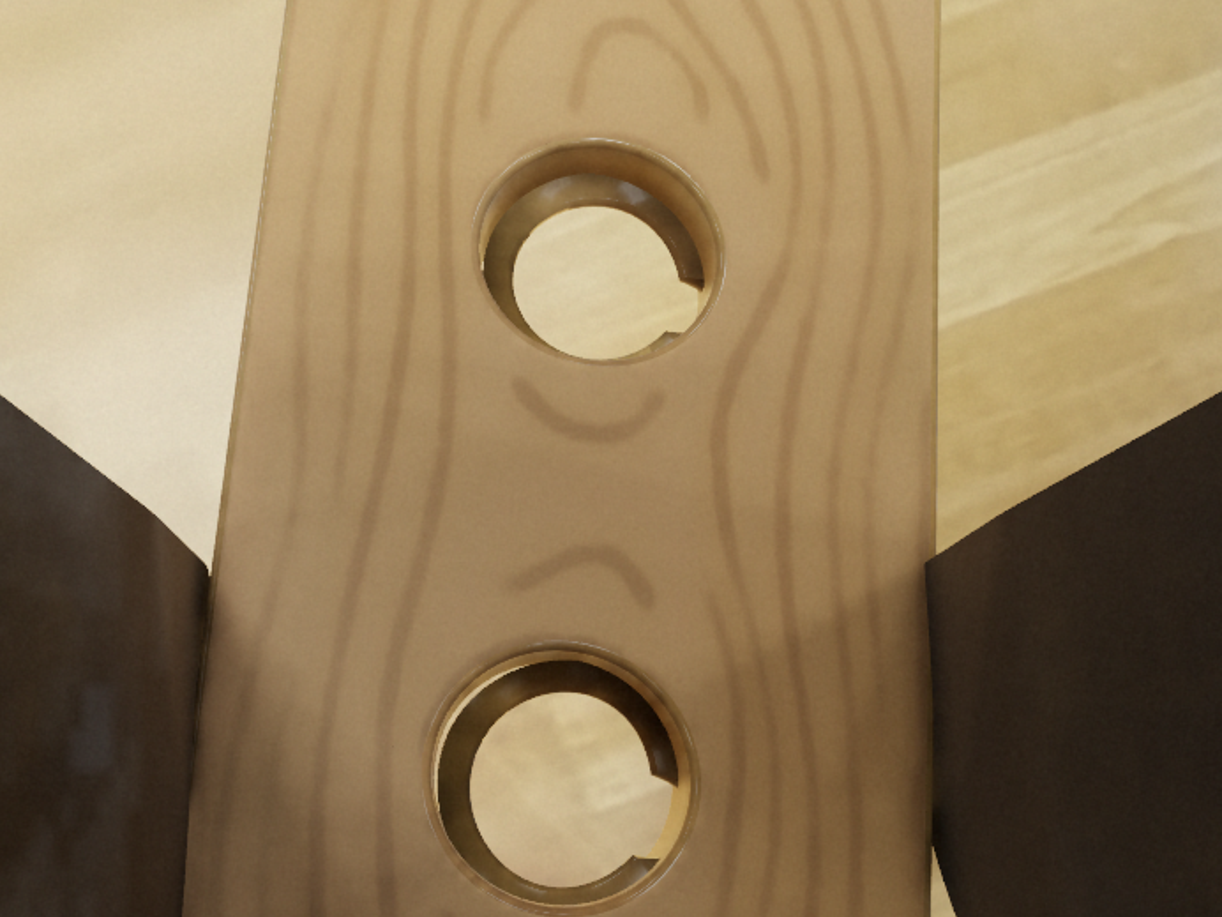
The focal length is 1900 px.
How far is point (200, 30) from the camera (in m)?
0.351
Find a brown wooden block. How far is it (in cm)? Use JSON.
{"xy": [769, 684], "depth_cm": 10.4}
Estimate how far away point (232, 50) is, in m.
0.348
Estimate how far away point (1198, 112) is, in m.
0.324
